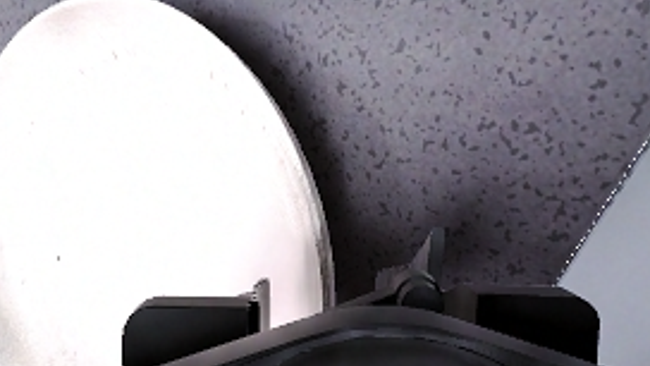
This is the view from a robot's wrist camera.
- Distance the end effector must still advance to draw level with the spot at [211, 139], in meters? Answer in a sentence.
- Along the gripper's pointing direction, the spot at [211, 139] lies ahead of the fingertips by 0.053 meters.
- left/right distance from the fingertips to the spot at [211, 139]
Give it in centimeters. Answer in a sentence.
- In the left-right direction, the spot at [211, 139] is displaced from the claw by 3.7 centimeters to the left.
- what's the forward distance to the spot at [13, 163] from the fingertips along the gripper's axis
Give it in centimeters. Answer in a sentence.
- Moving straight along its axis, the tool tip reaches the level of the spot at [13, 163] after 10.8 centimeters.
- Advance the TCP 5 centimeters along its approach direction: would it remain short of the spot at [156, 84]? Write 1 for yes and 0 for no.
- 1
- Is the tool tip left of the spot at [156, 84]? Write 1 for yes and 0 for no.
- 0
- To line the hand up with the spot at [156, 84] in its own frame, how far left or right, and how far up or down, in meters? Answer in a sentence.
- It's 0.059 meters to the left and 0.062 meters up in the gripper's frame.
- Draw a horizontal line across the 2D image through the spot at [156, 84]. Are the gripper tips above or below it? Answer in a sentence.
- The gripper tips appear below the spot at [156, 84] in the 2D image.
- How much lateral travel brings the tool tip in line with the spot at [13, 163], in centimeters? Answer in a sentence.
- The left/right displacement of the spot at [13, 163] relative to the tool tip is 13.4 centimeters to the left.
